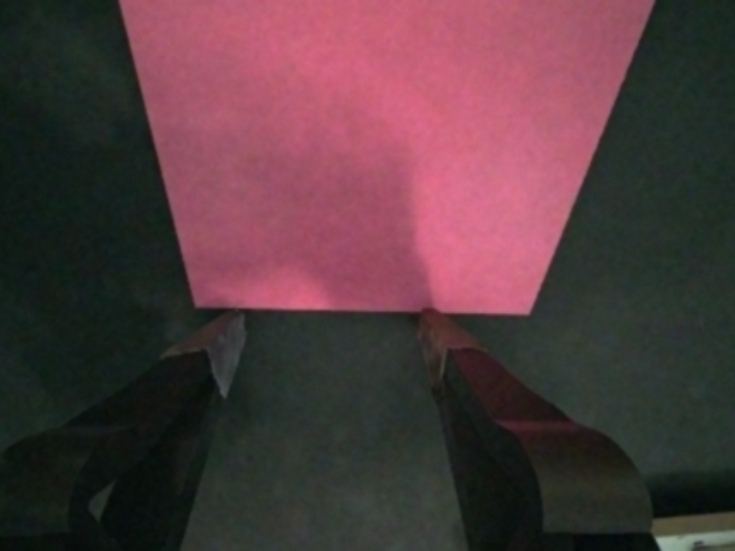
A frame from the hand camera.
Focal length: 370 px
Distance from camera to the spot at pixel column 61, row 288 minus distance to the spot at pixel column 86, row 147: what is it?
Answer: Approx. 25 millimetres.
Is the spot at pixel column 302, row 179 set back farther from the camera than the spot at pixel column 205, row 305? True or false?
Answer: False.
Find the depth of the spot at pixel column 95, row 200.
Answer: Approx. 108 millimetres.
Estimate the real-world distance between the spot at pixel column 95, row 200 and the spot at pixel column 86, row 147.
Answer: Approx. 16 millimetres.
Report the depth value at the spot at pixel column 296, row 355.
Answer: Approx. 148 millimetres.
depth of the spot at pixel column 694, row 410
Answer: Approx. 181 millimetres.
